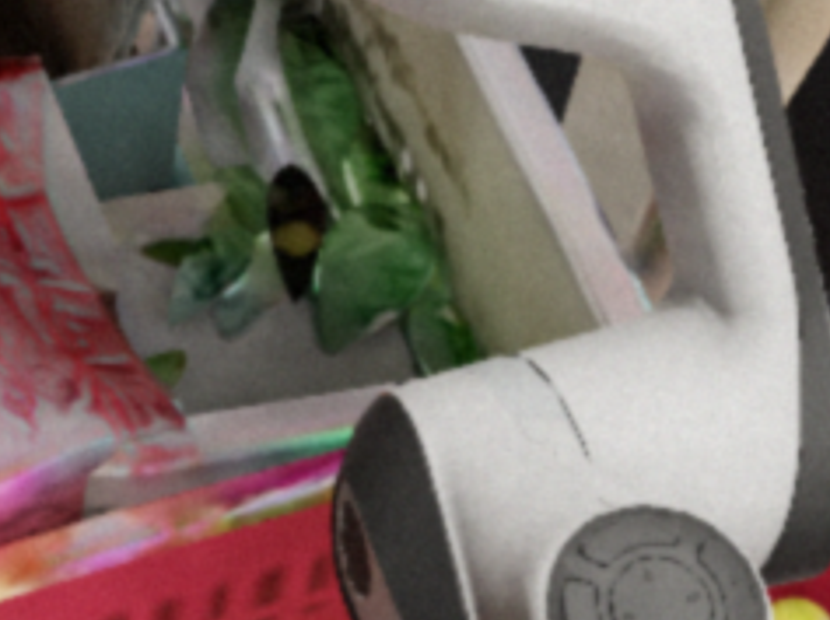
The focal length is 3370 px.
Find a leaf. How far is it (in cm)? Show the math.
Position in the image: (372, 285)
Edge pixels: (319, 273), (433, 273)
Size in pixels = 433 - 319 = 114 px
Physical size ≈ 4.9 cm
Distance from the camera = focal length * physical size / size in pixels = 3370 * 4.9 / 114 = 144.9 cm
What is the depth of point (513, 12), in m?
1.002
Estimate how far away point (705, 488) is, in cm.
108.4
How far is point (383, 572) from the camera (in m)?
1.061
